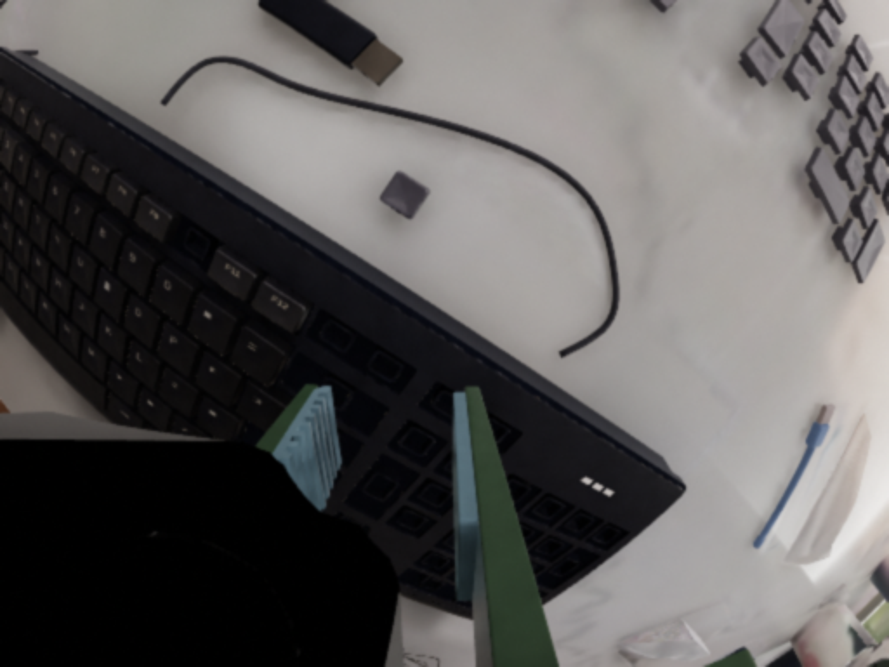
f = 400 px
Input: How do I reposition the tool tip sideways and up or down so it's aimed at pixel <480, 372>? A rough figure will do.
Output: 1 inch right, then 0 inches up
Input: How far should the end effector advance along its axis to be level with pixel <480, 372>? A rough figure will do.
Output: 1 inch
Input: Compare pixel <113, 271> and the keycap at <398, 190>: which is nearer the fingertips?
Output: the keycap at <398, 190>
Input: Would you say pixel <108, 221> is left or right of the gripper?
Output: left
